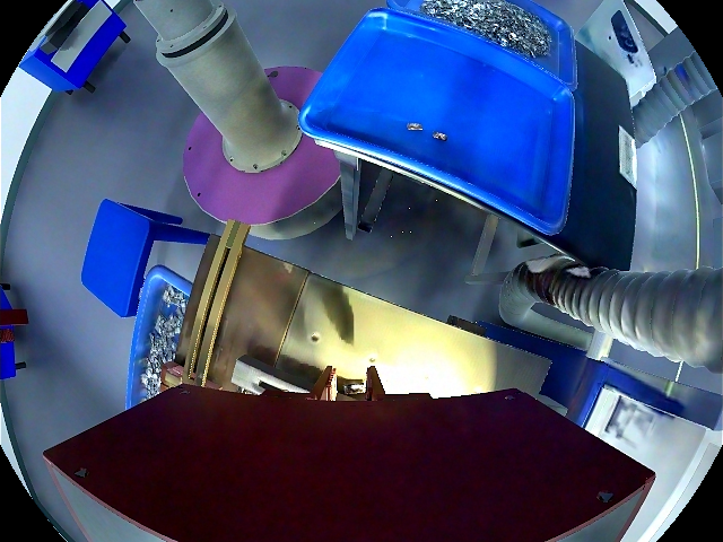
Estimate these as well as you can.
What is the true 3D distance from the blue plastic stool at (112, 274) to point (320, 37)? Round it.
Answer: 55 in
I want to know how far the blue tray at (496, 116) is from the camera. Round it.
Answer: 11 in
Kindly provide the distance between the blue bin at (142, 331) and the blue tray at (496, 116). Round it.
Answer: 21 in
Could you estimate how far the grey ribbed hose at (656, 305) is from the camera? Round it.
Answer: 5 in
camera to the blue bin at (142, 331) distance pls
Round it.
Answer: 11 in
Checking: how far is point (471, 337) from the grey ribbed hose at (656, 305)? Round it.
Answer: 7 in
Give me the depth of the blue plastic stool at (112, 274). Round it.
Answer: 21 in
